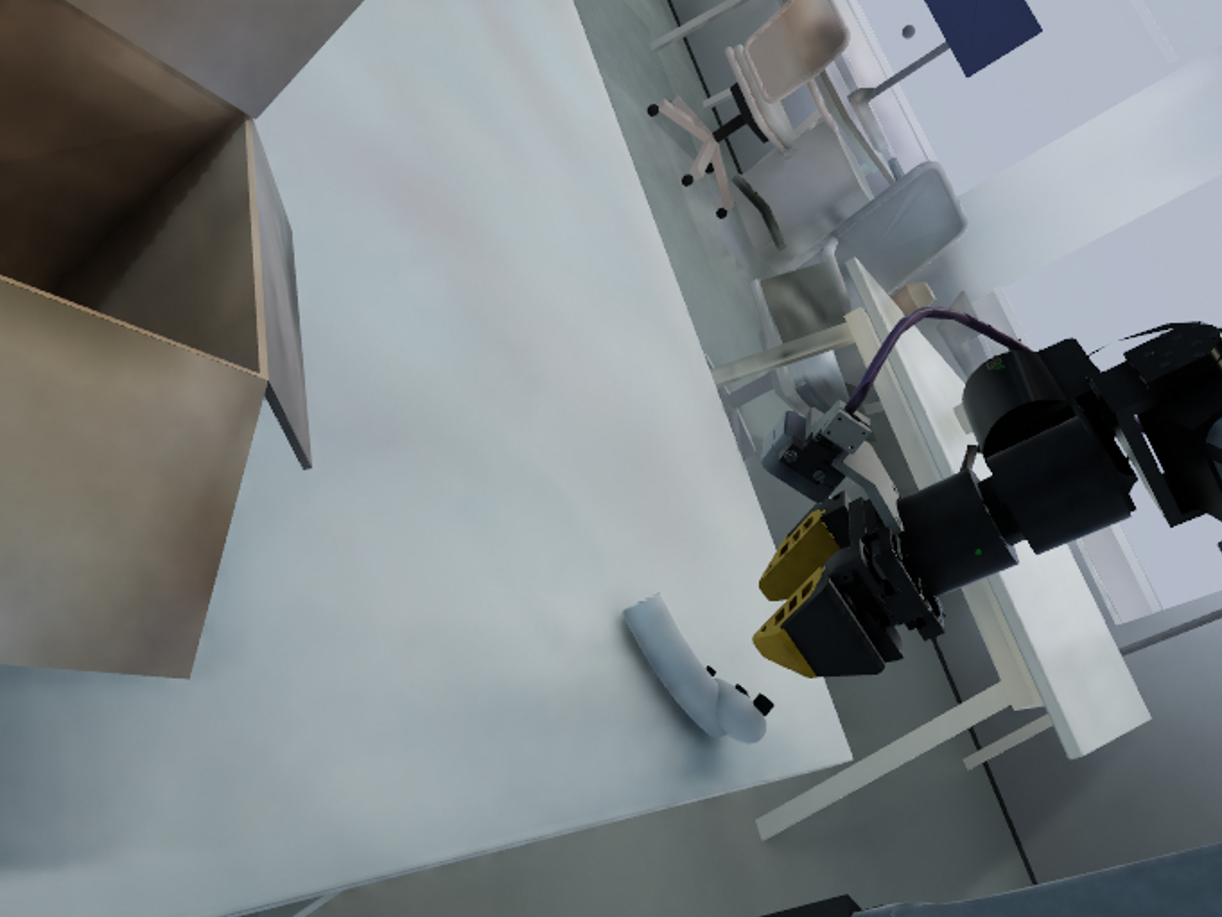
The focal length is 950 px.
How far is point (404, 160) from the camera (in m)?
0.658
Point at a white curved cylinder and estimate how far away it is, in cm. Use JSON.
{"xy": [650, 630], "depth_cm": 62.0}
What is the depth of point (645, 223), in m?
1.056
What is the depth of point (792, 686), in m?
0.833
